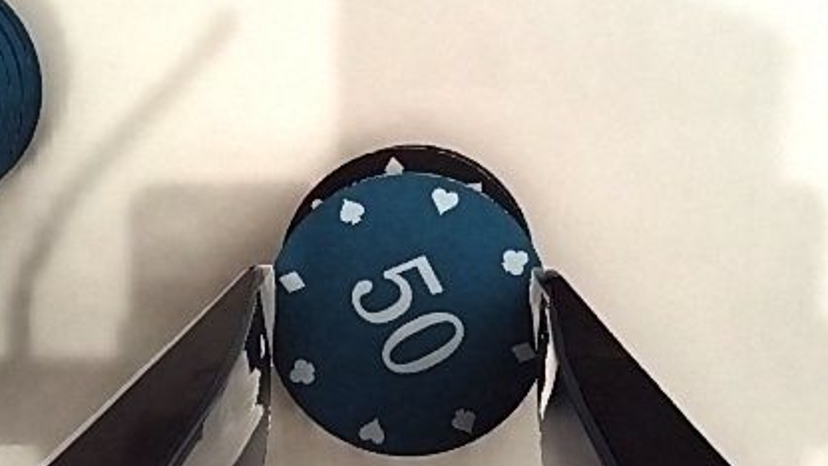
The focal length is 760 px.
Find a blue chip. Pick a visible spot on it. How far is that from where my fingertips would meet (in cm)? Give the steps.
Where the fingertips would meet: pixel (408, 305), depth: about 10.4 cm
Blue chip: pixel (430, 339), depth: about 10.3 cm
Forward = object depth - fingertip depth = 10.3 - 10.4 = -0.1 cm
Right of the fingertips: about 0.3 cm
Down from the fingertips: about 0.4 cm
Distance = sqrt(forward^2 + right^2 + down^2) = sqrt((-0.1)^2 + 0.3^2 + 0.4^2) = 0.5 cm
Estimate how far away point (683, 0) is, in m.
0.123
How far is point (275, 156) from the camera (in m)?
0.124
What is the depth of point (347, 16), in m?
0.123
